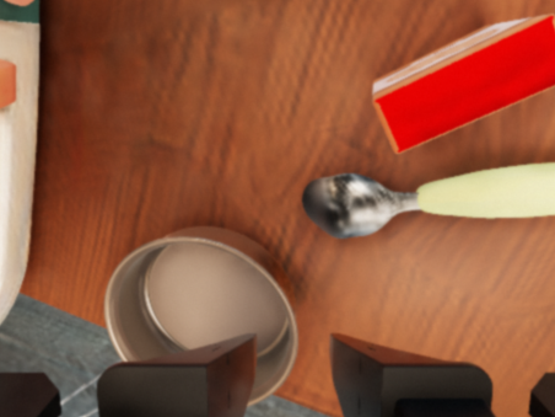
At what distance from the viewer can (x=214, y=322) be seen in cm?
24.7

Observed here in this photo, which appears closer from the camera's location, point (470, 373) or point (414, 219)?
point (470, 373)

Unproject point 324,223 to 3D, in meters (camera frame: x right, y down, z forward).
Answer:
(0.022, 0.007, 0.205)

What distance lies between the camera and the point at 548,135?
18.3 centimetres

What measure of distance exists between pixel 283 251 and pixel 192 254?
48 mm

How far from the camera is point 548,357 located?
0.216 m

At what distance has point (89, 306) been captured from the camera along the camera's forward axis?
0.262m

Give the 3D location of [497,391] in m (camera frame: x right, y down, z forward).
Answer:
(0.114, 0.095, 0.228)

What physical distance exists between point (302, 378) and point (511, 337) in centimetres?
11.1

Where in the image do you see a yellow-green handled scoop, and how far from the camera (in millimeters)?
(328, 199), 197 millimeters

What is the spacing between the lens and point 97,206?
0.780ft

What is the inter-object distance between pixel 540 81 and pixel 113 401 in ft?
0.454

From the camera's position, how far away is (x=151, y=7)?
19.8cm

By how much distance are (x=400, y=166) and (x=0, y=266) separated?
20.4cm

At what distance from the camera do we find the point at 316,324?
9.28 inches

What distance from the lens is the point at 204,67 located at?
0.202m

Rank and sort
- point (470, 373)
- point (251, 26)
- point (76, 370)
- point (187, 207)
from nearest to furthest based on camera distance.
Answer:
point (470, 373)
point (251, 26)
point (187, 207)
point (76, 370)

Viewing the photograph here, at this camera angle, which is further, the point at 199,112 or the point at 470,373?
the point at 199,112
